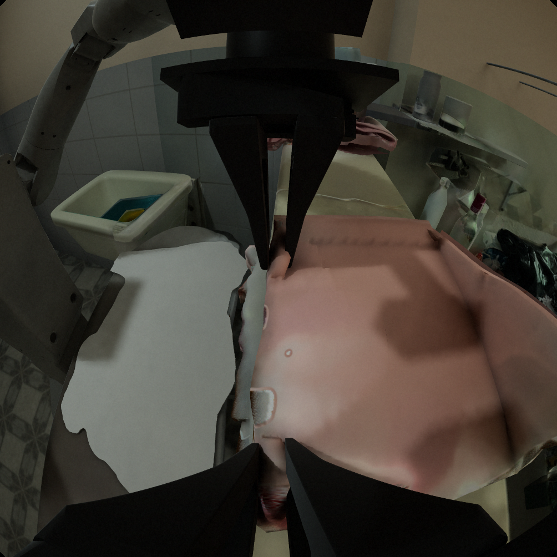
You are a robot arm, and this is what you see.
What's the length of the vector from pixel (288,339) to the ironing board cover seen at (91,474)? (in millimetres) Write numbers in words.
five hundred four millimetres

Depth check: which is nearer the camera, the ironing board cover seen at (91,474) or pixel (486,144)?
the ironing board cover seen at (91,474)

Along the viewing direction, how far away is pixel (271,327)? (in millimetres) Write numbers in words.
one hundred seventeen millimetres

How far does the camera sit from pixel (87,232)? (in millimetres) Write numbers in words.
eight hundred forty-nine millimetres

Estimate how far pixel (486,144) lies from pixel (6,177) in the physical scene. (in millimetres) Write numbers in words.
one thousand one hundred thirty-eight millimetres

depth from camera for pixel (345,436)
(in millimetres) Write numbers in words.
eighty-five millimetres

